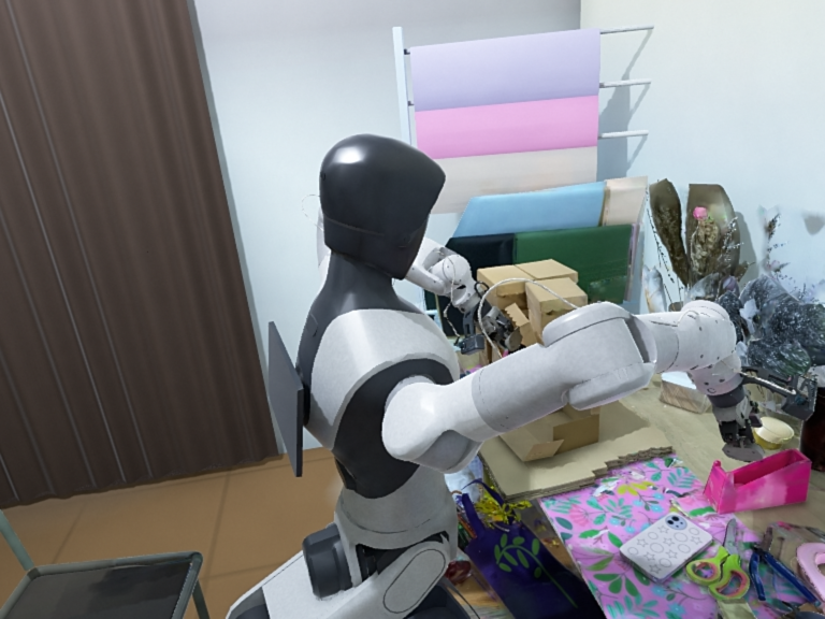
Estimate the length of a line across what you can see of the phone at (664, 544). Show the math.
Real span ≈ 8.6 cm
Endpoints: (650, 526), (682, 566)
Apparent span = √((682 − 650)² + (566 − 526)²) = 51 px
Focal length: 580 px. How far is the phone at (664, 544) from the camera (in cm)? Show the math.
Depth = focal length × real span ÷ apparent span = 580 × 8.6 ÷ 51 = 97.8 cm
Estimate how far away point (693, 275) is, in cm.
157.3
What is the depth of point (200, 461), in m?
2.591
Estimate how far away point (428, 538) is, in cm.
118.9
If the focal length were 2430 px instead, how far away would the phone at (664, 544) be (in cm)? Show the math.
Depth = focal length × real span ÷ apparent span = 2430 × 8.6 ÷ 51 = 409.8 cm
